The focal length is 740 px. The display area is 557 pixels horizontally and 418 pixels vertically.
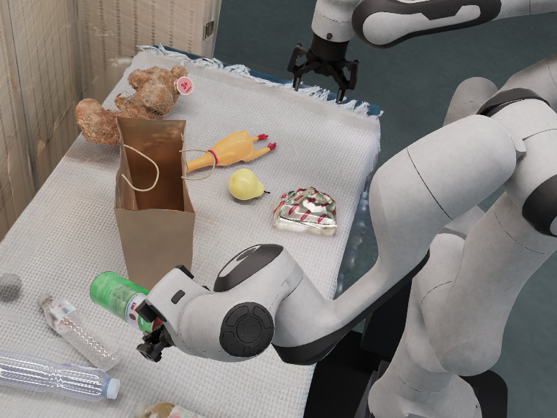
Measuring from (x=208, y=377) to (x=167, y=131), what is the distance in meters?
0.51

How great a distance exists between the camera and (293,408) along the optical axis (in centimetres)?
141.6

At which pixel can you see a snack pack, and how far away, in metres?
[292,209], 1.742 metres

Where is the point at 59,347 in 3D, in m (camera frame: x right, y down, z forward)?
(-0.426, 0.270, 1.443)

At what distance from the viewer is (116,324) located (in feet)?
4.92

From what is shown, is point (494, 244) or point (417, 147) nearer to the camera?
point (417, 147)

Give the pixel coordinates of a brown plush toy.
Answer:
(155, 93)

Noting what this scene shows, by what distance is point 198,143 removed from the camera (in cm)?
191.8

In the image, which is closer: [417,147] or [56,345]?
[417,147]

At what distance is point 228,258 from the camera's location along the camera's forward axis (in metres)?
1.66

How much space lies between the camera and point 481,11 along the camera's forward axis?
50.77 inches

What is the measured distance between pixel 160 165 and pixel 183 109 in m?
0.42

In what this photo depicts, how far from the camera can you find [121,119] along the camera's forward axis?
4.994ft

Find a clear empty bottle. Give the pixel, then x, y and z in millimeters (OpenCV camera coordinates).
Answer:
[64,320], at (-412, 214, 1429)

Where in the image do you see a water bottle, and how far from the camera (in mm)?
(75, 386), 1333 mm

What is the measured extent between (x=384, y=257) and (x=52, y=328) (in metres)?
0.80

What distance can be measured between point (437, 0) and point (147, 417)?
896mm

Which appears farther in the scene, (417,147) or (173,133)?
(173,133)

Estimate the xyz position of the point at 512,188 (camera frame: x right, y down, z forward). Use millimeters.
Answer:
(296, -26, 932)

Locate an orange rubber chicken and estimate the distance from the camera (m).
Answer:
(233, 152), 1.842 m

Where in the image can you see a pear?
(244,185)

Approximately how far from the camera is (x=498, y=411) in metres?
2.13

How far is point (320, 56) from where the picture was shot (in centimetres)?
149.5
